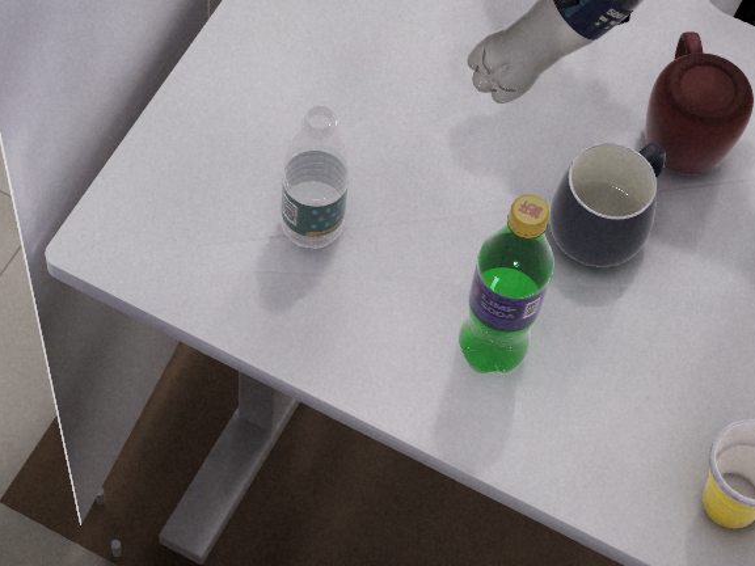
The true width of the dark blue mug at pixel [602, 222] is 9 cm.
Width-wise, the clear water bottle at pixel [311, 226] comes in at 6 cm.
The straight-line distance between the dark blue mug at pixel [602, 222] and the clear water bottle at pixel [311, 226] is 26 cm.
